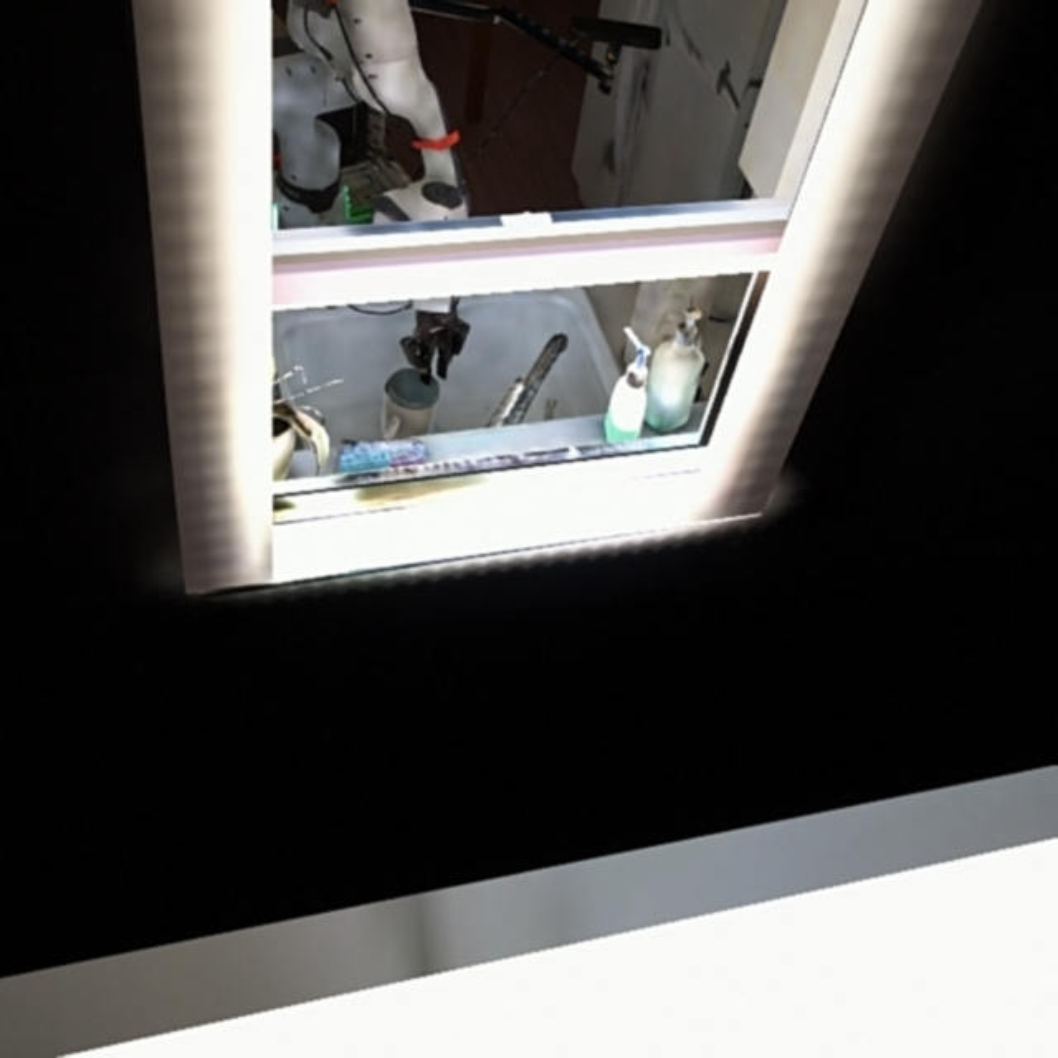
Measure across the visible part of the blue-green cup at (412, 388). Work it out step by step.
Actual size ≈ 8.9 cm
Edges: (390, 388), (439, 388)
Apparent size = 439 − 390 = 49 px
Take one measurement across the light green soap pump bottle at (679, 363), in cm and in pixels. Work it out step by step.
Actual size ≈ 7.2 cm
Edges: (653, 356), (702, 370)
Apparent size = √((702 − 653)² + (370 − 356)²) = 51 px
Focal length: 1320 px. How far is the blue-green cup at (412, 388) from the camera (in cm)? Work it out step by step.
Depth = focal length × actual size ÷ apparent size = 1320 × 8.9 ÷ 49 = 239.8 cm
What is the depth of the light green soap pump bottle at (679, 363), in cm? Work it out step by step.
Depth = focal length × actual size ÷ apparent size = 1320 × 7.2 ÷ 51 = 186.4 cm
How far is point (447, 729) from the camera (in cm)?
216.5
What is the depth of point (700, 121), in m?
3.123
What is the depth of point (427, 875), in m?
2.605
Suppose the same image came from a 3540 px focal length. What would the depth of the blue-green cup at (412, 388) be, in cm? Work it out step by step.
Depth = focal length × actual size ÷ apparent size = 3540 × 8.9 ÷ 49 = 643.0 cm
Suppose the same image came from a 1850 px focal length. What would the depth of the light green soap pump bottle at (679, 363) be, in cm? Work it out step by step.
Depth = focal length × actual size ÷ apparent size = 1850 × 7.2 ÷ 51 = 261.2 cm
